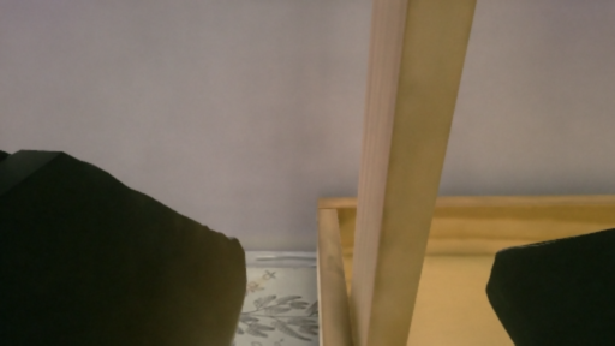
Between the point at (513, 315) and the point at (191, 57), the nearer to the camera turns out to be the point at (513, 315).
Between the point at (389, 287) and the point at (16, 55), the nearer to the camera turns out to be the point at (389, 287).
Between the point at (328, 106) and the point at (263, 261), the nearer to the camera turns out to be the point at (328, 106).
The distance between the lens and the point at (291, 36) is 23.4cm.
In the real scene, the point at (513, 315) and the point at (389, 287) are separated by 5.4cm, point to point.
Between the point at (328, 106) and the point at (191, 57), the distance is 10.1cm.
